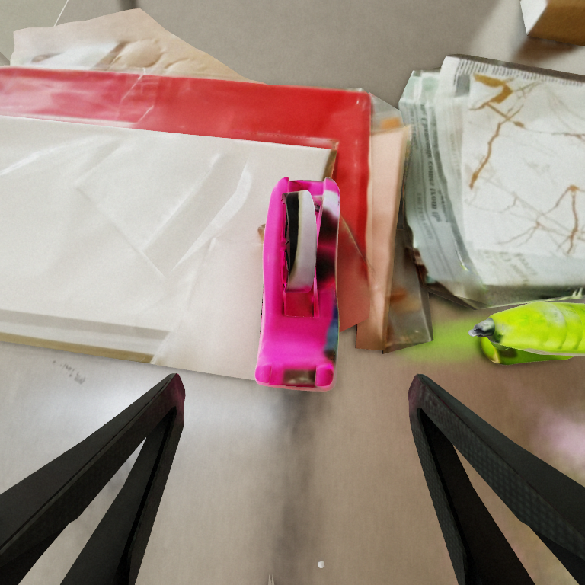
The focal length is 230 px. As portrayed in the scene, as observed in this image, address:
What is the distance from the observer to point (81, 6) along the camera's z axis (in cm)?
42.6

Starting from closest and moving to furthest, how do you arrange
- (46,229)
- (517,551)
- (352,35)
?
(517,551), (46,229), (352,35)

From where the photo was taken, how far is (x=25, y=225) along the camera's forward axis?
304 millimetres

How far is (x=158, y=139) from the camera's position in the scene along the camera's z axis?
0.326 m

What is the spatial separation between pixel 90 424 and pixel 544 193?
63.2 cm

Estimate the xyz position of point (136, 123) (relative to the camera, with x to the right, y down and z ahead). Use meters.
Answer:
(-0.228, -0.248, 0.339)

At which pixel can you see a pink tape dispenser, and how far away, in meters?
(291, 358), 0.185 meters

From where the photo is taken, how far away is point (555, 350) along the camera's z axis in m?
0.164

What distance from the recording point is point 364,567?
0.227 m

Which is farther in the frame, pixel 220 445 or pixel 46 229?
pixel 46 229

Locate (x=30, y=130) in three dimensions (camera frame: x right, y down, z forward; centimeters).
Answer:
(-37.5, -23.2, 33.3)

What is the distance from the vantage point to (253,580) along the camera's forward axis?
0.740 feet

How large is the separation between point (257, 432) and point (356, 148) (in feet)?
1.265

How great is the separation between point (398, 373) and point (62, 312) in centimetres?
40.7

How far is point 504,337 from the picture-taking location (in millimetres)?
177

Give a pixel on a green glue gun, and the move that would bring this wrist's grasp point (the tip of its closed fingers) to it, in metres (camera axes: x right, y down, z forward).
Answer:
(553,337), offset (0.181, -0.008, 0.065)

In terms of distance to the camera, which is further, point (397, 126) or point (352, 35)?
point (352, 35)

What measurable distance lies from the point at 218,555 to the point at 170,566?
0.157 feet

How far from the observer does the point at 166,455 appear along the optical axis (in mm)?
83
